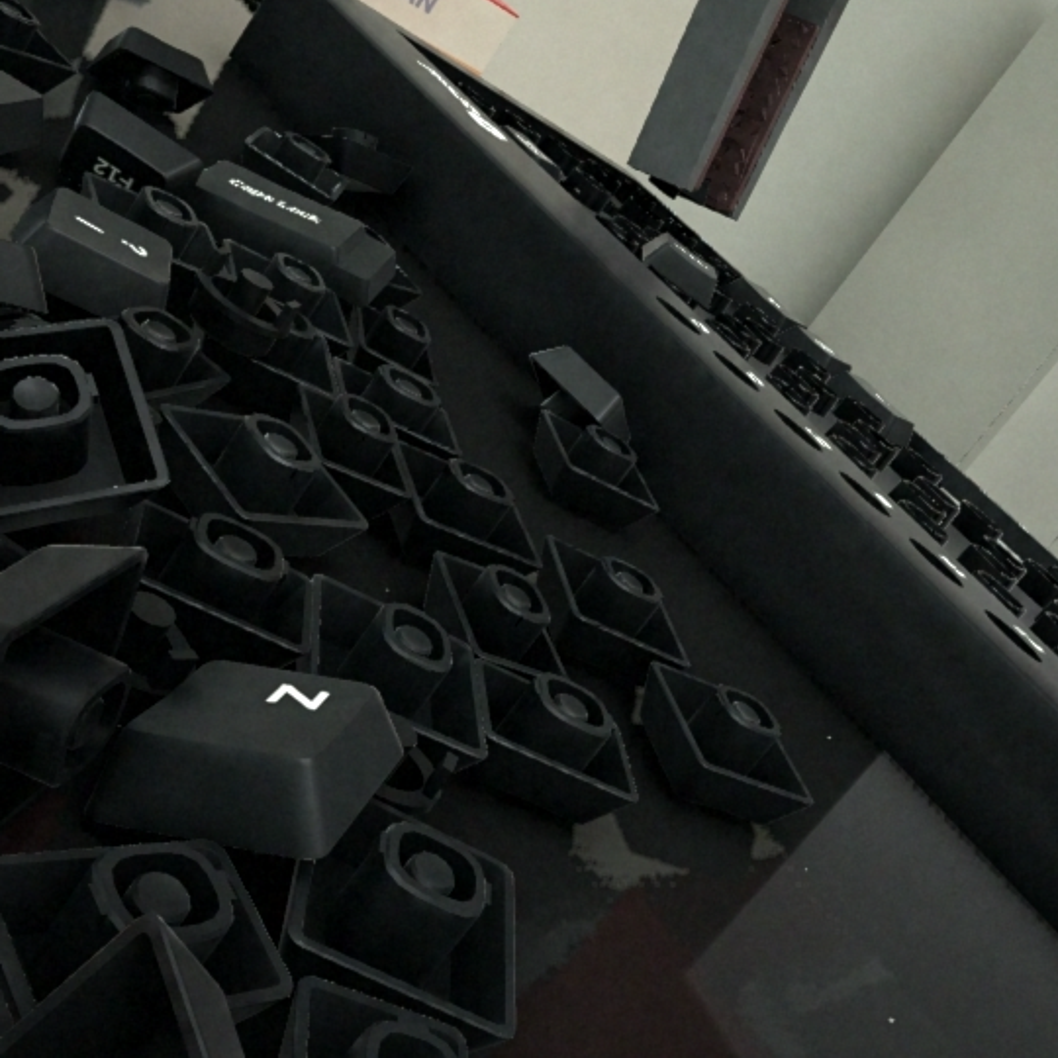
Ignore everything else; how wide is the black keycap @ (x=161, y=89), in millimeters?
~12 millimeters
